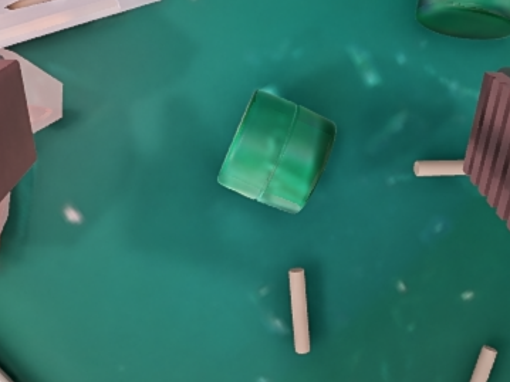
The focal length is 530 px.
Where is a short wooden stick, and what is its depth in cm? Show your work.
Position in the image: (299, 310)
Edge pixels: (296, 268), (302, 353)
Size in pixels = sqrt((302 - 296)**2 + (353 - 268)**2) = 85 px
Real size ~ 3.1 cm
Depth = focal length * real size / size in pixels = 530 * 3.1 / 85 = 19.3 cm
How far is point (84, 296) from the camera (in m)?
0.18
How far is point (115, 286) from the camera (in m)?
0.18
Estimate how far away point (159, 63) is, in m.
0.17
